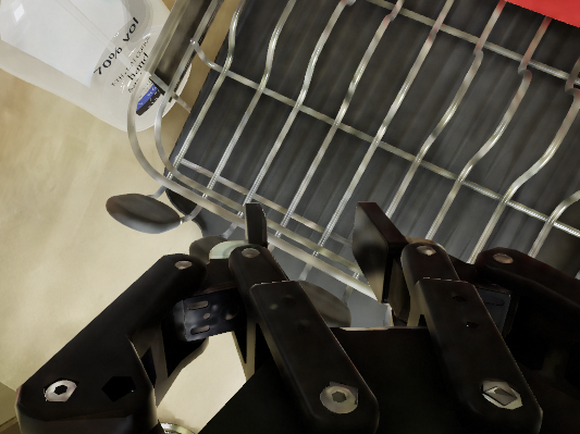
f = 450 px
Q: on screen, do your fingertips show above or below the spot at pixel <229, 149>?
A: The fingertips appear below the spot at pixel <229, 149> in the picture.
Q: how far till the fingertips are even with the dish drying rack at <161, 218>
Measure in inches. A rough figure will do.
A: It's 4 in.
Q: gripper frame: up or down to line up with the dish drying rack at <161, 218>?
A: Move down.
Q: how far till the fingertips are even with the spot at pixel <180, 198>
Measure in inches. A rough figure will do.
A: It's 7 in.
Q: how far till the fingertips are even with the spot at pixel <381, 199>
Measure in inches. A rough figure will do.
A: It's 6 in.
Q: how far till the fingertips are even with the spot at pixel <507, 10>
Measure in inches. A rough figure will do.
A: It's 8 in.
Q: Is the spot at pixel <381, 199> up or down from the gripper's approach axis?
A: In the gripper's own frame, the vertical direction toward the spot at pixel <381, 199> is down.
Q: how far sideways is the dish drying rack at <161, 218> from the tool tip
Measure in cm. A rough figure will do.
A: 7 cm to the left, roughly.
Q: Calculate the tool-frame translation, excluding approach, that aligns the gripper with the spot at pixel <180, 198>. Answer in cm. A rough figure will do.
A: Go 7 cm to the left and 6 cm down.
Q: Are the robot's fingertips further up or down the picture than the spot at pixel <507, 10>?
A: The robot's fingertips are further down in the picture.
